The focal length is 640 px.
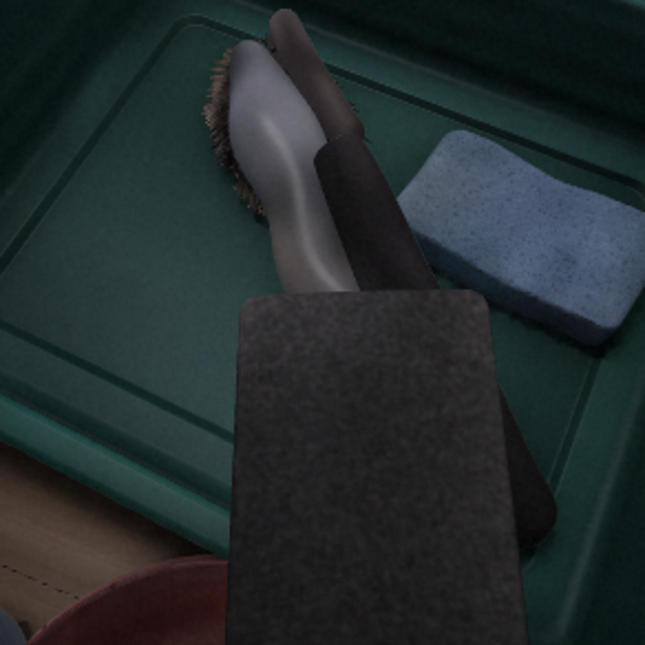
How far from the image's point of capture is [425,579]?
107 mm

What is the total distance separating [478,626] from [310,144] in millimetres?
205

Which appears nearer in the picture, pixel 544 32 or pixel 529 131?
pixel 544 32

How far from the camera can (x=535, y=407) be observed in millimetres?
267

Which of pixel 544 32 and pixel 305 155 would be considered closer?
pixel 305 155

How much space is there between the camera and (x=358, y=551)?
0.109m

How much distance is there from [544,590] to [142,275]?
0.703 feet

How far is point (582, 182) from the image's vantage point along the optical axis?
1.022ft

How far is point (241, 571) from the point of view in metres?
0.108

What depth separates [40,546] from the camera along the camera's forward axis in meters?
0.251

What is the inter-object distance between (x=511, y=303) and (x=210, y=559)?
0.545ft

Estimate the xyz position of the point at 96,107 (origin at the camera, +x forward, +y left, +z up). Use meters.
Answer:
(0.329, 0.114, 0.108)

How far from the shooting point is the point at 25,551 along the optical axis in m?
0.250

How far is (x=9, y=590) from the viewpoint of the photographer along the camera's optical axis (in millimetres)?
244

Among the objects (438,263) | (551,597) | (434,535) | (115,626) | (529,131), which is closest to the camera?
(434,535)

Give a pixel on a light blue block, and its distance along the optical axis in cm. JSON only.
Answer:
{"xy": [513, 224], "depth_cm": 27.8}

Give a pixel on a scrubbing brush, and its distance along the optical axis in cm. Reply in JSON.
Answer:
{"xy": [341, 224], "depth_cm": 24.1}

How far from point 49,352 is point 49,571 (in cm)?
9.0

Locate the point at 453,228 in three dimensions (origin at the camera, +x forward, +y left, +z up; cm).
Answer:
(27.8, -5.7, 4.0)
